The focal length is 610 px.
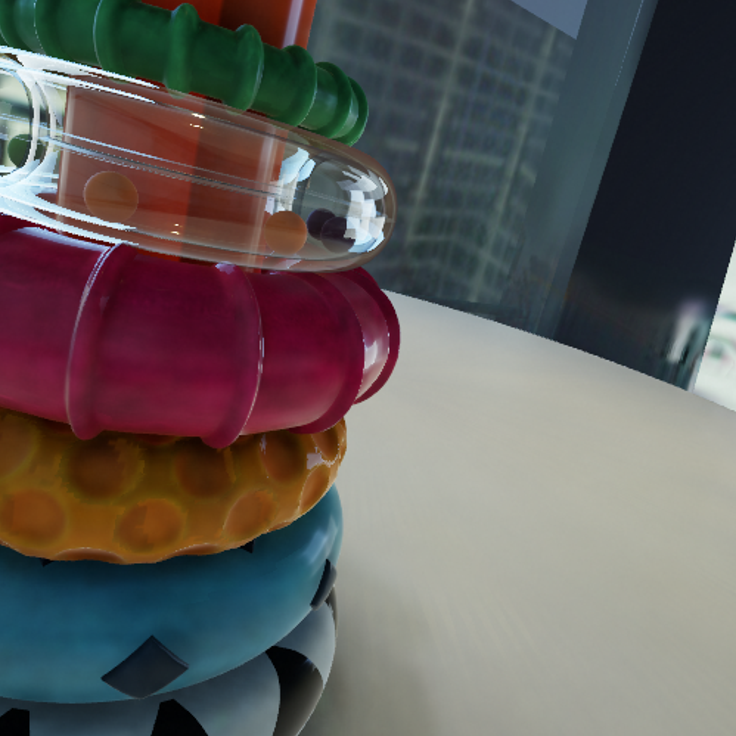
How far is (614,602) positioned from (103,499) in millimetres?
194

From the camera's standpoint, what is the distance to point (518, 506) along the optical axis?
277 mm

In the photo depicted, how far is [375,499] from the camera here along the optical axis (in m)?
0.250

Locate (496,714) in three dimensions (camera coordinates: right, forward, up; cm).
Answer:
(3.2, 15.4, -8.8)

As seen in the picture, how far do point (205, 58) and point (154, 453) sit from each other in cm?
5.6

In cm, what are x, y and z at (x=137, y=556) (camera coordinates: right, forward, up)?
(-3.4, 9.1, -2.8)

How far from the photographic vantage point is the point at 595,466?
1.169ft

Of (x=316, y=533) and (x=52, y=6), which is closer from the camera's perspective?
(x=52, y=6)

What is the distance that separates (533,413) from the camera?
43.4 centimetres

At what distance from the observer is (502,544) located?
0.239 m

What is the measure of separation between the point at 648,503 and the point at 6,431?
1.027 feet

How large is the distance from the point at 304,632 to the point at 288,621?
0.019 metres

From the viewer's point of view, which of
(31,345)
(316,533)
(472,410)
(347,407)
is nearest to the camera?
(31,345)

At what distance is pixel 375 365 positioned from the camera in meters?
0.108

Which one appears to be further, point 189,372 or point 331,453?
point 331,453

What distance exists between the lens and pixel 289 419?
0.095 metres

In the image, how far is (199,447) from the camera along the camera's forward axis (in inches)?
3.73
